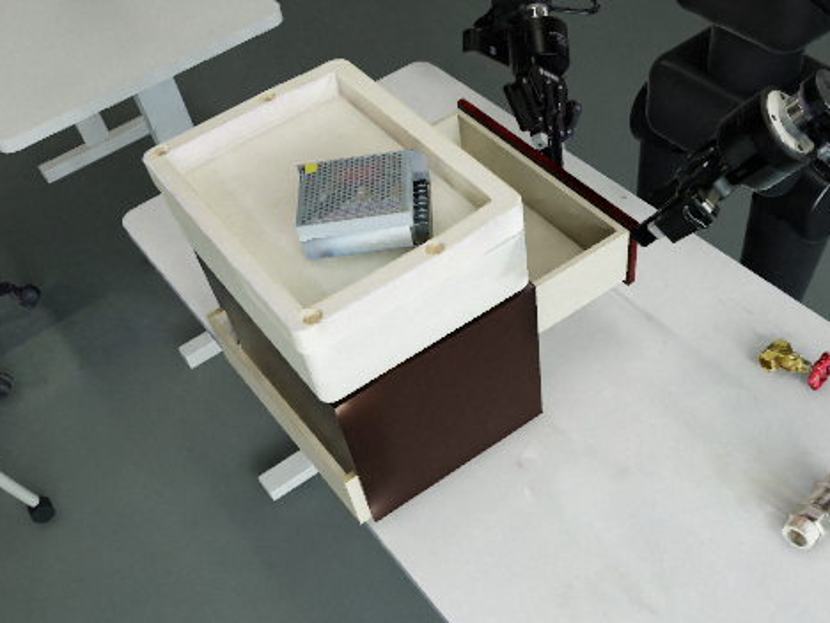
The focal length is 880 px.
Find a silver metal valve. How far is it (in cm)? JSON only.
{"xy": [798, 533], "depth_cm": 90.7}
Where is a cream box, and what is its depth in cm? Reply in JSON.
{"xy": [364, 313], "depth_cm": 76.9}
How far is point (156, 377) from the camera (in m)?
2.20
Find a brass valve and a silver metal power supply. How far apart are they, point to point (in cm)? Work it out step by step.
Brass valve: at (779, 354), depth ≈ 103.0 cm
Silver metal power supply: at (350, 212), depth ≈ 80.3 cm
Gap across the image ≈ 49.3 cm
Depth gap = 103.0 - 80.3 = 22.7 cm
Straight-line distance = sqrt(gap across the image^2 + depth gap^2) = sqrt(49.3^2 + 22.7^2) = 54.3 cm
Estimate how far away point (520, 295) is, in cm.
87.6
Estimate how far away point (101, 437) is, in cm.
210.0
